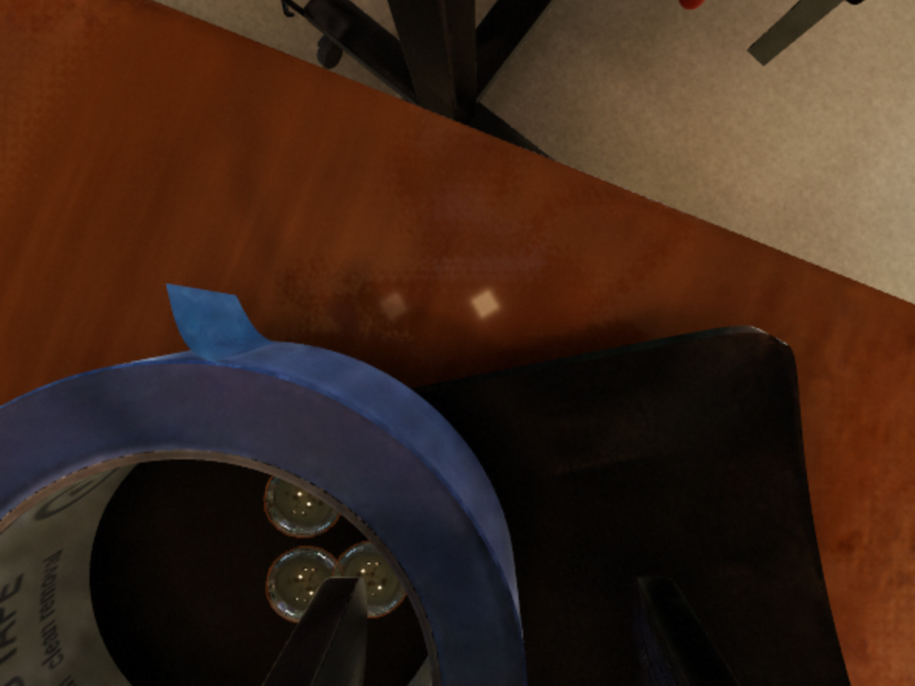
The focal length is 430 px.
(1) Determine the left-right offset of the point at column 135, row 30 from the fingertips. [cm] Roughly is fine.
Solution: Looks like 9 centimeters left.
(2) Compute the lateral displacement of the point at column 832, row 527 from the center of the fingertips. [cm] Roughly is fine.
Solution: Something like 9 centimeters right.
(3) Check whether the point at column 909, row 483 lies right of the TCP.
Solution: yes
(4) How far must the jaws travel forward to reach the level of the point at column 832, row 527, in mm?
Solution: Around 35 millimeters forward.
